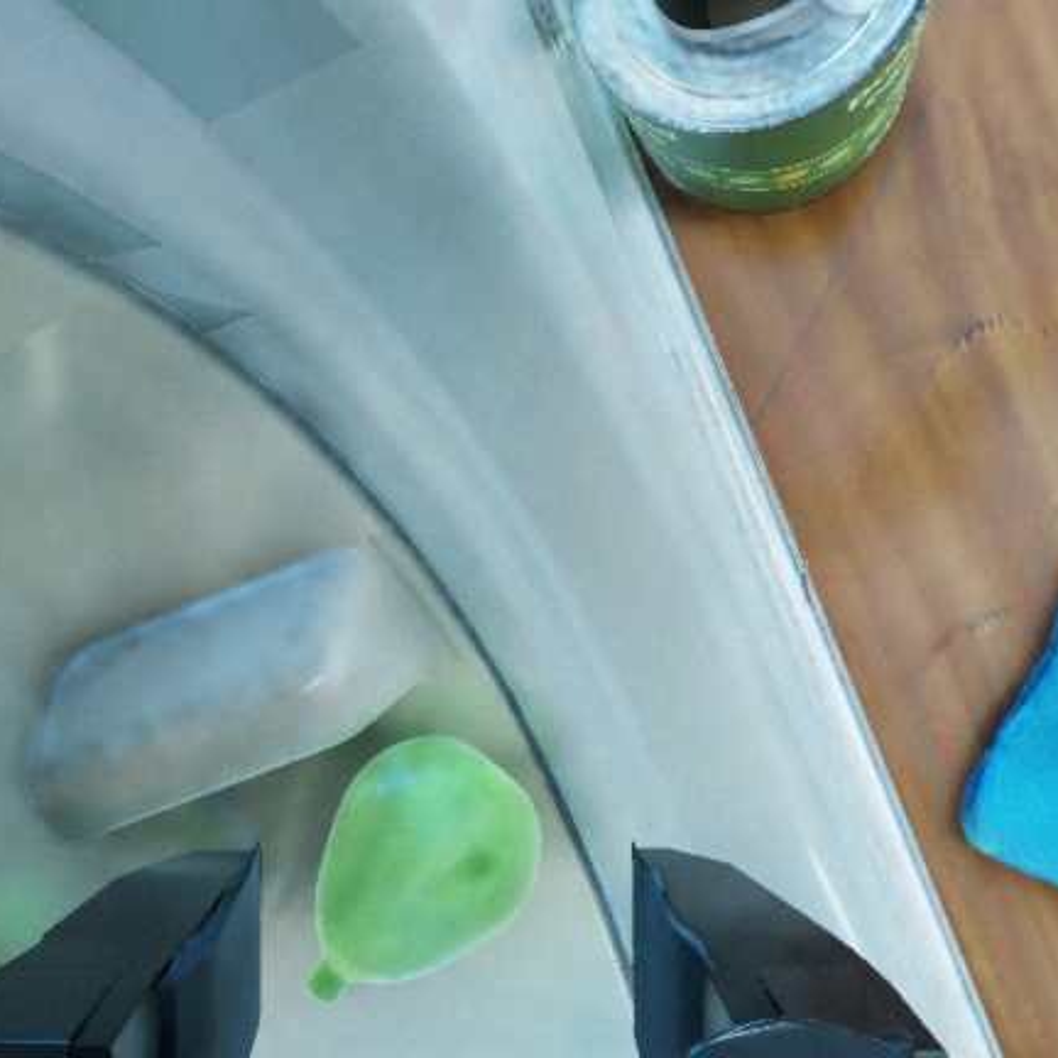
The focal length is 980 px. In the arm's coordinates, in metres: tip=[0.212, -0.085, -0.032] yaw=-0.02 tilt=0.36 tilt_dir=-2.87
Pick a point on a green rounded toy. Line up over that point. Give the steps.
Green rounded toy: at (473, 836)
Spot straight below the gripper: (499, 860)
Offset right in the image ≈ -0.003 m
Offset up in the image ≈ 0.004 m
Image right, in the arm's axes = (cos(yaw), sin(yaw)) = (cos(-0.02), sin(-0.02)) = (1.000, -0.020)
Image up, in the arm's axes = (-sin(yaw), cos(yaw)) = (0.020, 1.000)
Move = offset right · image right + offset up · image up = -0.003 · (1.000, -0.020) + 0.004 · (0.020, 1.000) = (-0.003, 0.004) m
New position = tip + move = (0.212, -0.085) + (-0.003, 0.004) = (0.209, -0.081) m
Length of the move = √((-0.003)² + 0.004²) = 0.005 m
Lined up already (within 0.02 m)? 0.005 < 0.02, so yes
